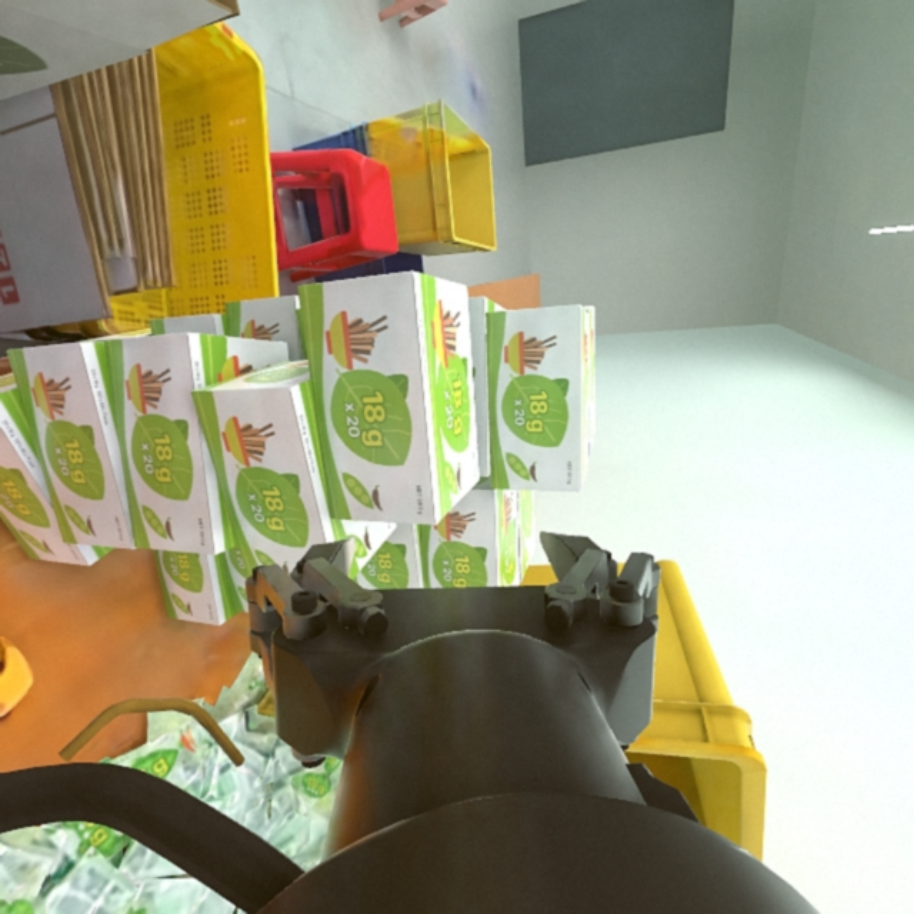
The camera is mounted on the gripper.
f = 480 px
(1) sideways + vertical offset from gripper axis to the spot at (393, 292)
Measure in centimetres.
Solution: To center the spot at (393, 292) on the tool axis, the gripper moves 2.7 cm left and 12.1 cm up.
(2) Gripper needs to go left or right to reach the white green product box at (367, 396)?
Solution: Going by the photo, left.
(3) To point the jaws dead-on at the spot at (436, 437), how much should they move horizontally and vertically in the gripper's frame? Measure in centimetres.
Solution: The alignment correction needed for the spot at (436, 437) in the gripper frame is 0.5 cm left and 4.4 cm up.
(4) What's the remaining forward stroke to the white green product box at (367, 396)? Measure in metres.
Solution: Close to 0.050 m.
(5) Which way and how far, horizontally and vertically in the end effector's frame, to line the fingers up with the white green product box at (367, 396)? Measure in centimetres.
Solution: The gripper should go 4.4 cm left and 6.7 cm up.
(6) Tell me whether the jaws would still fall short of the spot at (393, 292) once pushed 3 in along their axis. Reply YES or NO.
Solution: NO
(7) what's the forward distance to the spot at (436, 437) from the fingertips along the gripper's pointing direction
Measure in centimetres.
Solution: 5.0 cm from the fingertips.
